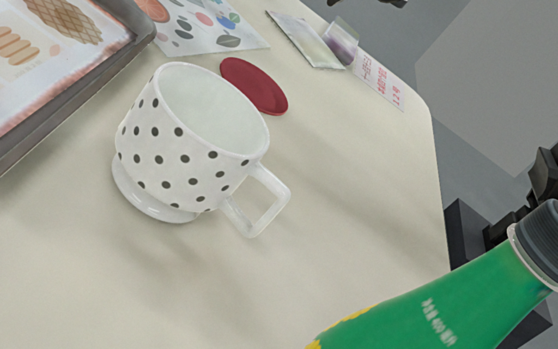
Question: How wide is the white polka dot mug at pixel (x=179, y=155)?
Options: 5 in | 8 in | 3 in
Answer: 5 in

Question: Seen from the camera, which is farther off, the white polka dot mug at pixel (x=179, y=155) or the purple white packet at pixel (x=348, y=38)?
Options: the white polka dot mug | the purple white packet
Answer: the purple white packet

